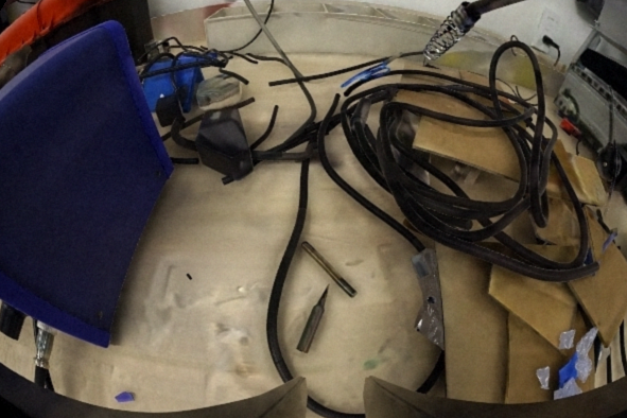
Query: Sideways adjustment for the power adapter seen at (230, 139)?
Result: left: 7.8cm
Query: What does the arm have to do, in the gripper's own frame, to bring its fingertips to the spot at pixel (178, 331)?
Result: left: 9.1cm / down: 2.2cm / forward: 4.4cm
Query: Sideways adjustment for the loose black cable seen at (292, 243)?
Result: left: 2.5cm
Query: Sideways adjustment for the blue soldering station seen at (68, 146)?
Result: left: 13.1cm
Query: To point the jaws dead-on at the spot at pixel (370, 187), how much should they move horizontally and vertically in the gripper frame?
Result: right: 3.1cm / up: 4.7cm
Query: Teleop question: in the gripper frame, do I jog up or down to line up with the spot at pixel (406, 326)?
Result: down
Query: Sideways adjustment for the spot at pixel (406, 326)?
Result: right: 4.4cm
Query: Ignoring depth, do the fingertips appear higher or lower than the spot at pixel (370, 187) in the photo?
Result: lower
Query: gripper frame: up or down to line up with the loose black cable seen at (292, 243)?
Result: up
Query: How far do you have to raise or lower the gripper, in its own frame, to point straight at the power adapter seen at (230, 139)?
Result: up: 8.6cm
